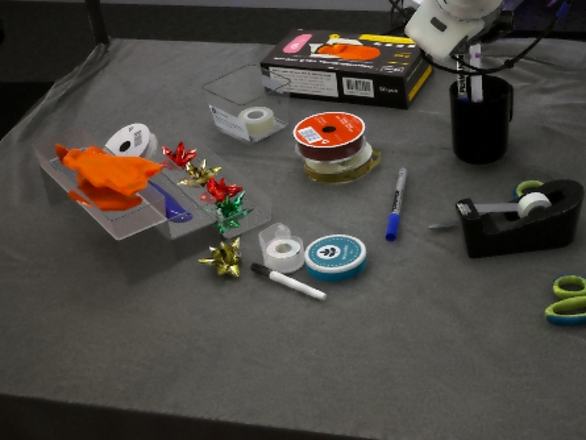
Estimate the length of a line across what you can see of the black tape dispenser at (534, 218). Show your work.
Physical span ~ 15.1 cm
Edge pixels: (461, 233), (581, 209)
Apparent span = sqrt((581 - 461)**2 + (233 - 209)**2) = 122 px
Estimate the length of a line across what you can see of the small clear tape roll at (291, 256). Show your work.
Physical span ~ 5.4 cm
Edge pixels: (263, 253), (302, 242)
Apparent span = sqrt((302 - 263)**2 + (253 - 242)**2) = 41 px
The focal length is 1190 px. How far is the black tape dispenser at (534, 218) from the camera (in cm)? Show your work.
Distance from the camera = focal length * physical span / apparent span = 1190 * 15.1 / 122 = 147.3 cm
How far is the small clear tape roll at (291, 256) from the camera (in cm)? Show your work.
Distance from the camera = focal length * physical span / apparent span = 1190 * 5.4 / 41 = 156.7 cm
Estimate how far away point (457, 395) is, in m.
1.283
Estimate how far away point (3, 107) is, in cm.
254.6
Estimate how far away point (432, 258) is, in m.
1.495
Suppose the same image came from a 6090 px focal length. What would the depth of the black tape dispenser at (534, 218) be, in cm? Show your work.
Distance from the camera = focal length * physical span / apparent span = 6090 * 15.1 / 122 = 753.8 cm
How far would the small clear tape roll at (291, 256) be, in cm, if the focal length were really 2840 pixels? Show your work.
Distance from the camera = focal length * physical span / apparent span = 2840 * 5.4 / 41 = 374.0 cm
